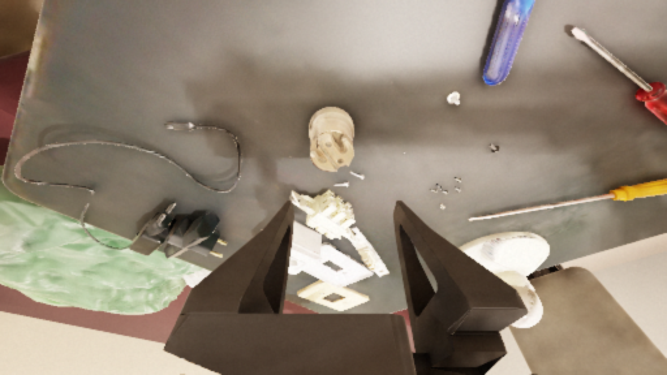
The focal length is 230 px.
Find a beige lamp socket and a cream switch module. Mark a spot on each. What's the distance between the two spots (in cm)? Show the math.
Beige lamp socket: at (340, 130), depth ~ 17.8 cm
Cream switch module: at (336, 216), depth ~ 25.5 cm
Gap across the image ~ 7.6 cm
Depth gap = 25.5 - 17.8 = 7.7 cm
Straight-line distance = sqrt(gap across the image**2 + depth gap**2) = sqrt(7.6**2 + 7.7**2) = 10.8 cm
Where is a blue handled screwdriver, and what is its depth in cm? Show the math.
Position in the image: (515, 29)
Edges: (494, 36), (519, 45)
Span in the image = sqrt((519 - 494)**2 + (45 - 36)**2) = 27 px
Real span ~ 1.8 cm
Distance = focal length * real span / span in the image = 230 * 1.8 / 27 = 15.3 cm
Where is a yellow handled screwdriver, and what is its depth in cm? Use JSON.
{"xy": [661, 184], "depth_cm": 25.1}
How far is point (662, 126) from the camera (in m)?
0.22
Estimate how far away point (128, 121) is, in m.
0.21
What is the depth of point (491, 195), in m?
0.28
